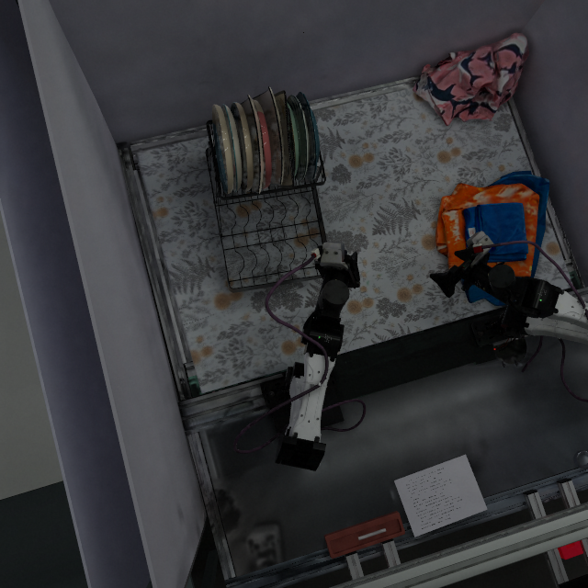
Which of these two is further from the camera: the cream round plate at (220, 131), the pink cloth at (480, 73)?
The pink cloth
Estimate the distance that separates the blue cloth at (527, 176) and the cream round plate at (220, 131). Answer in meters.
0.90 m
How far away does the black dish rack at (313, 188) sit from the point where this was shot? Answer in meters.
1.80 m
How far into the scene is pixel (356, 480), counting from the camera? Answer in meters.
1.73 m
Tell me the distance from the viewpoint to the blue cloth at (527, 176). Answer in meters.
1.87 m
